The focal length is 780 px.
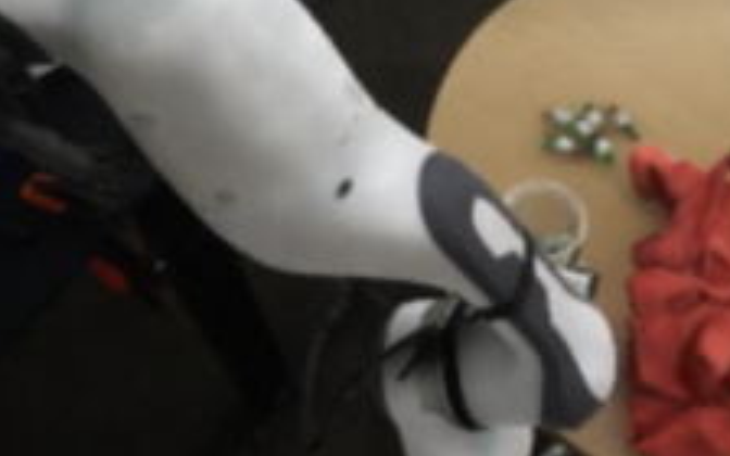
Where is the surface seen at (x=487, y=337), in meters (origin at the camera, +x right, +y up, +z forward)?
(0.087, -0.076, 0.545)

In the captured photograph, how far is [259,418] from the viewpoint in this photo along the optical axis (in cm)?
153.5

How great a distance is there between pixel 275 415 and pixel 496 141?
83.4 cm

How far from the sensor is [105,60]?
35.4cm

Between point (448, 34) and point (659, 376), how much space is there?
59.77 inches

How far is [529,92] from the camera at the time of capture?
1.031 meters

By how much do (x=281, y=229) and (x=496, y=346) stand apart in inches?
7.93

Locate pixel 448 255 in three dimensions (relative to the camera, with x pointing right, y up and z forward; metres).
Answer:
(0.048, -0.015, 0.433)

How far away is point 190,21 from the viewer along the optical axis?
0.340 metres

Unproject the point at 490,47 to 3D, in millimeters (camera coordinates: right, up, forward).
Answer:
(180, 257, 1081)

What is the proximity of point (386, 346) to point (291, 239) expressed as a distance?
193mm

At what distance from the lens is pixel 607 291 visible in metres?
0.867

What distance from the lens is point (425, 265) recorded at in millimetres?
437

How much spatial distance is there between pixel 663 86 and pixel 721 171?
0.237 meters

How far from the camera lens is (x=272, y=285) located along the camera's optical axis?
68.89 inches

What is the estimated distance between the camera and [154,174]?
78.8 cm

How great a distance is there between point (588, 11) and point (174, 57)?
0.896 metres

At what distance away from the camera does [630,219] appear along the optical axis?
91.1 cm
